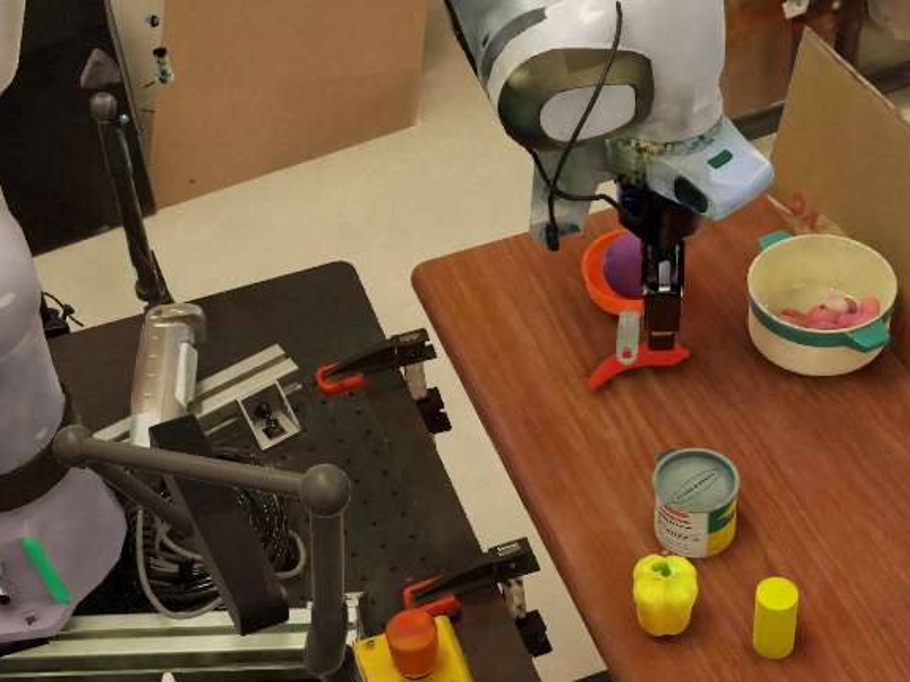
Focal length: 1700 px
> In this image, which is closer: the yellow bell pepper at (659, 602) or the clamp at (413, 357)?
the yellow bell pepper
> how far away is the cream pot at (847, 275) from the clamp at (413, 357)
Report lengths in m.
around 0.39 m
> The tin can at (694, 537) from the yellow bell pepper at (659, 602), distance (m)?
around 0.09 m
